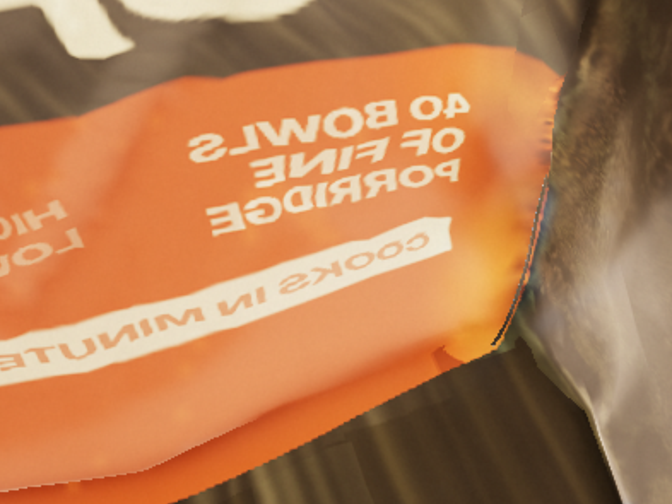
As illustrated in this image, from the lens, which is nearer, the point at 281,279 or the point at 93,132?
the point at 93,132

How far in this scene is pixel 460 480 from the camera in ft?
0.451

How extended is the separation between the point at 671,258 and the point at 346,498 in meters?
0.102

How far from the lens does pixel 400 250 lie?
0.142m

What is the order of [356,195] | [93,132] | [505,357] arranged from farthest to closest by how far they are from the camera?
[505,357] > [356,195] > [93,132]

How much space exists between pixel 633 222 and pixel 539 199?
50 millimetres

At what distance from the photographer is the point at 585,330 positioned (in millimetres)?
139

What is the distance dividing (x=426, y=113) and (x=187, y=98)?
0.051m

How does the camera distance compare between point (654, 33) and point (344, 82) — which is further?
point (344, 82)

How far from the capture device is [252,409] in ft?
0.485

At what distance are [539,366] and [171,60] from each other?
0.138 m

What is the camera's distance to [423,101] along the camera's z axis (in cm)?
11.0

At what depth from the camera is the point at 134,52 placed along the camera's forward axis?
0.088 meters

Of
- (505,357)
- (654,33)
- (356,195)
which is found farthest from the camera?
(505,357)

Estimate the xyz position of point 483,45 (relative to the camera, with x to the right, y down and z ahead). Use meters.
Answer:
(0.029, -0.042, 0.099)

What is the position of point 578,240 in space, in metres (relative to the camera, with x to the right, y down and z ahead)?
(0.062, -0.003, 0.126)

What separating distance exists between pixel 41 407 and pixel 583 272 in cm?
14.9

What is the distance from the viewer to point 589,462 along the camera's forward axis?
0.138 m

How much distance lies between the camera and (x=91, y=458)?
131 mm

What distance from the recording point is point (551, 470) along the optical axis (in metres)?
0.138

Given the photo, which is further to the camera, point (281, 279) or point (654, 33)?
point (281, 279)

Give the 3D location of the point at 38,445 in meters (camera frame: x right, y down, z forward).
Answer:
(-0.083, 0.053, 0.126)

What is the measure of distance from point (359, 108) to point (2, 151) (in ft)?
0.252
